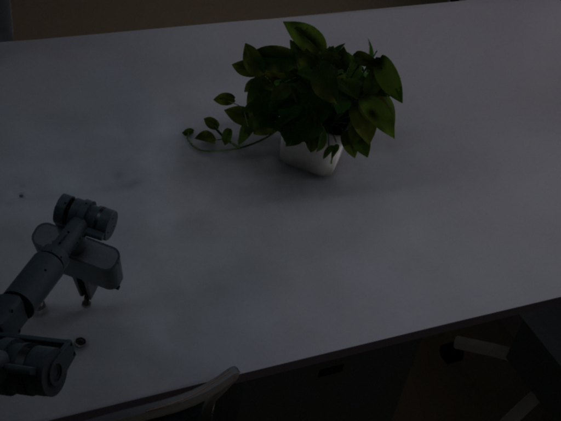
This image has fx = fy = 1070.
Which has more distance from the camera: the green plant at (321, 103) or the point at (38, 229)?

green plant at (321, 103)

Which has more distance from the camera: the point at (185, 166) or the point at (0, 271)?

point at (185, 166)

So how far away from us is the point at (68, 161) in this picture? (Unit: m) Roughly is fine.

2.4

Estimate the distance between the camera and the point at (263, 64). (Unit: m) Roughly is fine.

2.3

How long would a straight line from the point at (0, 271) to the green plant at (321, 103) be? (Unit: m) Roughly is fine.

0.8

